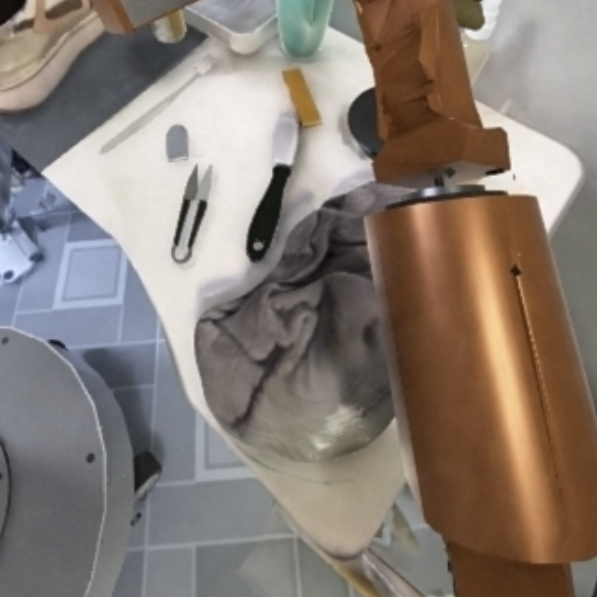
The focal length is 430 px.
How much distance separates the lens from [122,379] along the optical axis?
3.562 feet

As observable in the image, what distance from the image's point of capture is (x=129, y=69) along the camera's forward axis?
1.439 ft

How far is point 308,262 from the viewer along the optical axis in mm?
308

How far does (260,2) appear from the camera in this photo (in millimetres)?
438

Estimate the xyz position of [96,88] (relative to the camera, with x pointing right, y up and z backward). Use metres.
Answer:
(-0.245, 0.256, -0.430)

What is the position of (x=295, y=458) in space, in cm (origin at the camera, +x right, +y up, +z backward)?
(-0.7, -8.5, -33.7)

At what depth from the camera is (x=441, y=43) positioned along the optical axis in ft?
0.465

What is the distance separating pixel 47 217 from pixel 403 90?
128.8cm

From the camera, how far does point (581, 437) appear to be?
0.477ft

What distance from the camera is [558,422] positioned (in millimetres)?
142

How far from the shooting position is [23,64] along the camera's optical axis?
37.1cm

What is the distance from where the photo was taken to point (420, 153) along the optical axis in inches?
5.97

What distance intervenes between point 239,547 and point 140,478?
0.257m

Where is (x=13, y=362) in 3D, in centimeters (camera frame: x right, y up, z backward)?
(-48.1, -7.8, -74.2)
